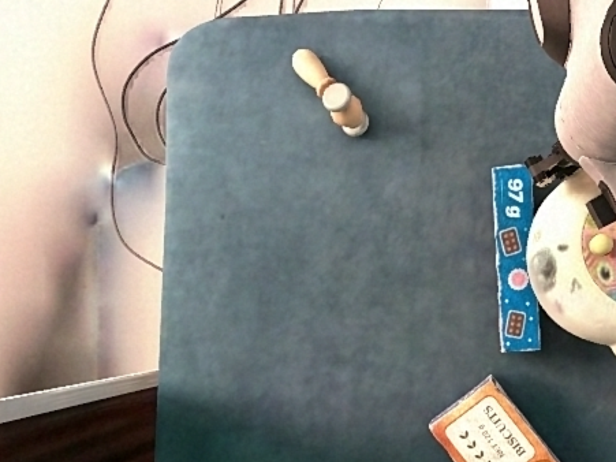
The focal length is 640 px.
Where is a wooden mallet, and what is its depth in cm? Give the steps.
Pixel: (303, 60)
Opposite edges: (300, 49), (363, 132)
Size in pixels = sqrt((363 - 300)^2 + (132 - 49)^2) = 104 px
Physical size ≈ 12.7 cm
Depth = focal length * physical size / size in pixels = 640 * 12.7 / 104 = 78.2 cm
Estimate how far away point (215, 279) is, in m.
0.838
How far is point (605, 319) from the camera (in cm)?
65.2
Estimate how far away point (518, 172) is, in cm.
73.0
